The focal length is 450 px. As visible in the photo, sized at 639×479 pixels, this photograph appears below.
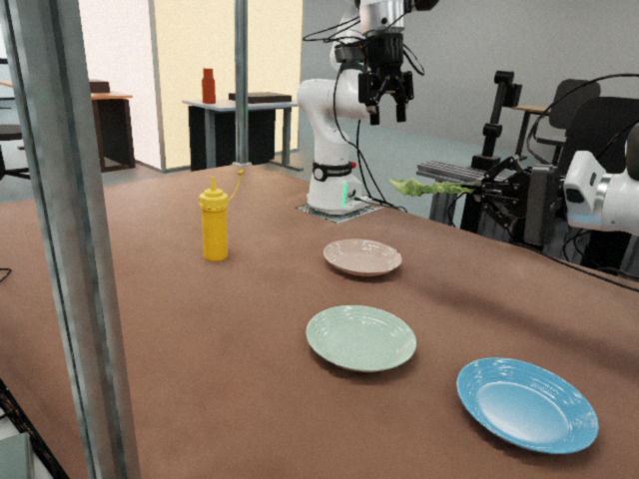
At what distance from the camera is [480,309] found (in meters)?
0.97

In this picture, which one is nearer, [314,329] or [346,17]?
[314,329]

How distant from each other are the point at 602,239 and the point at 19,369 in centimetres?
158.1

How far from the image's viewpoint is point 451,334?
2.860 feet

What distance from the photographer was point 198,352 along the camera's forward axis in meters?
0.77

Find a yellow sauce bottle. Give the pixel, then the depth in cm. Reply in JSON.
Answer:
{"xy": [213, 219], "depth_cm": 105.6}

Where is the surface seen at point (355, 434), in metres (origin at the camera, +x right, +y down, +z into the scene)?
(0.051, 0.274, 0.629)

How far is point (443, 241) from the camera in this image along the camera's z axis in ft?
4.30

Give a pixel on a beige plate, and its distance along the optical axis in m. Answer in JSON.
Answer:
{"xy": [373, 252], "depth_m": 1.193}

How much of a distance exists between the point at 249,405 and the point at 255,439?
0.212 ft

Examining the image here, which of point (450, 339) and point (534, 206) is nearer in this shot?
point (534, 206)

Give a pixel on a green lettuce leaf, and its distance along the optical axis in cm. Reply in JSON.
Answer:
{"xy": [412, 187], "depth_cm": 88.0}

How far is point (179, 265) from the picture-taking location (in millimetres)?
1070

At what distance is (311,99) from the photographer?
1350 mm

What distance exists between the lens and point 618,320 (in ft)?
3.15

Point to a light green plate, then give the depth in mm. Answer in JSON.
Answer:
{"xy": [367, 333], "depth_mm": 851}

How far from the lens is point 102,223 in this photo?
0.37m

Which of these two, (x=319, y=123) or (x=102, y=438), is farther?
(x=319, y=123)

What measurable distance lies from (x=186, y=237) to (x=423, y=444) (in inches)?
33.39

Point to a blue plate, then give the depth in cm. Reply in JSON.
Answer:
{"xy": [502, 392], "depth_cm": 72.2}

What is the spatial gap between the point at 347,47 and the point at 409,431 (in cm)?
74.4

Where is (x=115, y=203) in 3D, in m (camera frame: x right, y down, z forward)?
(-0.661, -0.118, 1.450)
